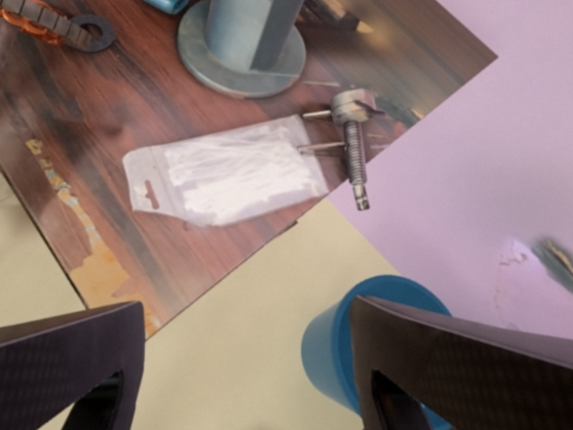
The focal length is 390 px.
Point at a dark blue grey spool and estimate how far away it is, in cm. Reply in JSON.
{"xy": [237, 60], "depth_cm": 40.7}
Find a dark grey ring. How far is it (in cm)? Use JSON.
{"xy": [97, 48], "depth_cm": 40.2}
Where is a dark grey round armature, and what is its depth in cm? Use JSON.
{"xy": [40, 19], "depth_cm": 29.3}
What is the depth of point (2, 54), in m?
0.331
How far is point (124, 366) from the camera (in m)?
0.065
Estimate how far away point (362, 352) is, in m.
0.070
